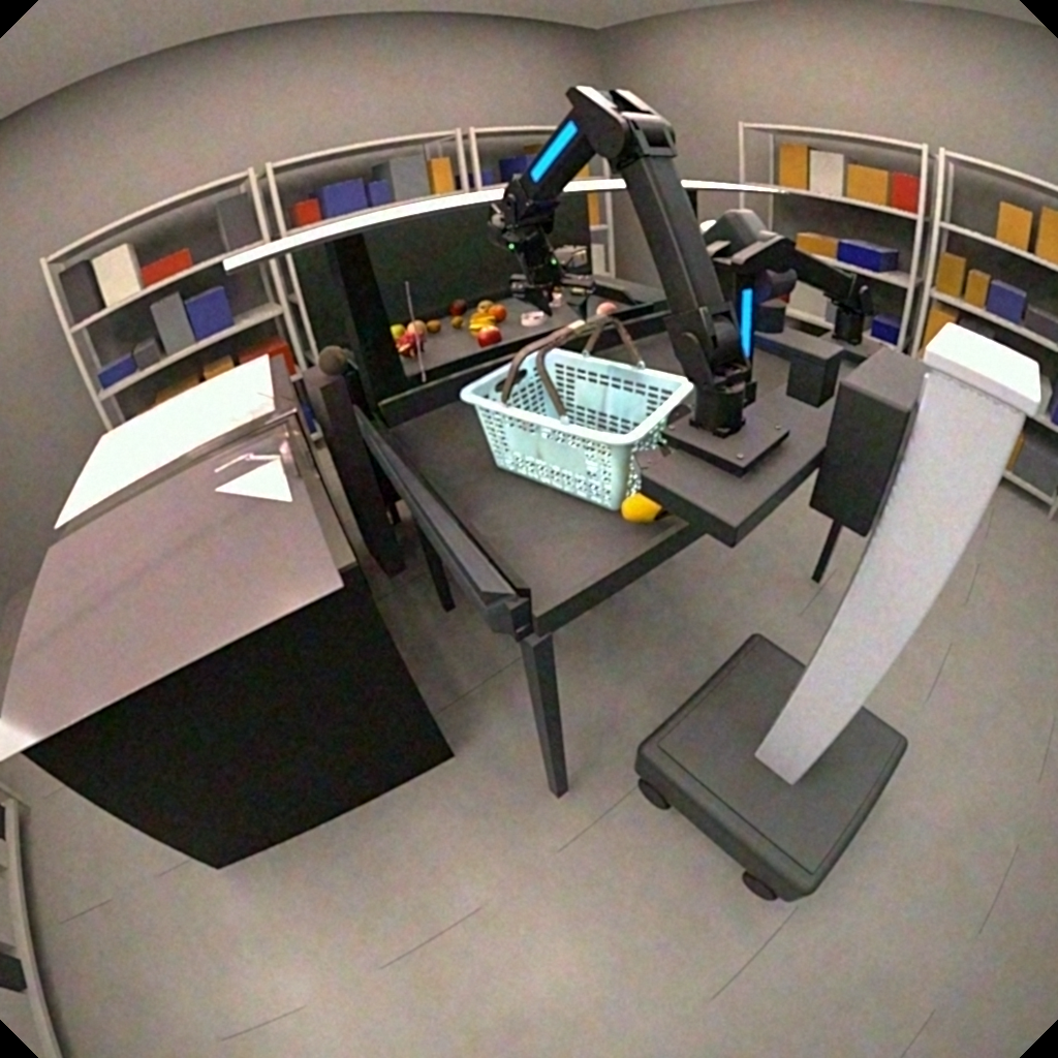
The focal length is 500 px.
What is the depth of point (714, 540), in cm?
200.1
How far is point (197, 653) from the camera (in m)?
0.705
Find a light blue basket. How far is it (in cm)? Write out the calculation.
Location: (518, 447)
Endpoints: (520, 475), (634, 344)
Apparent size = sqrt((634 - 520)^2 + (475 - 344)^2) = 174 px
Actual size ≈ 37.8 cm
Depth = focal length * actual size / apparent size = 500 * 37.8 / 174 = 108.6 cm
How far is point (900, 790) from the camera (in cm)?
107.2
